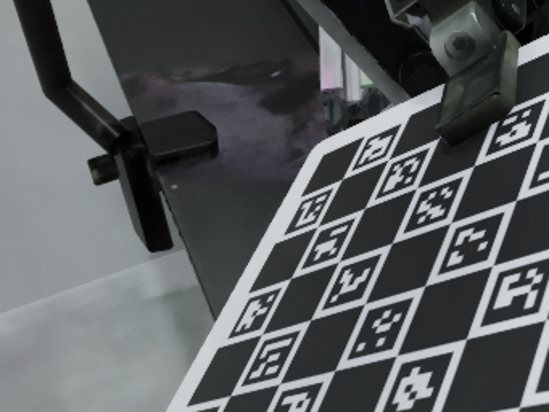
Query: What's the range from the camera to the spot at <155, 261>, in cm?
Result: 167.2cm.
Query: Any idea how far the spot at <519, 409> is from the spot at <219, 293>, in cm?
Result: 42.1cm.
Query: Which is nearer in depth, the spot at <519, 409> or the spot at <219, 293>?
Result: The spot at <519, 409>.
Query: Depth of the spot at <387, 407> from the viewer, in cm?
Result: 21.0cm.
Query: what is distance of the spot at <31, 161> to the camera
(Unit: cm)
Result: 189.4cm.
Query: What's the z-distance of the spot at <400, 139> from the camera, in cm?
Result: 30.2cm.
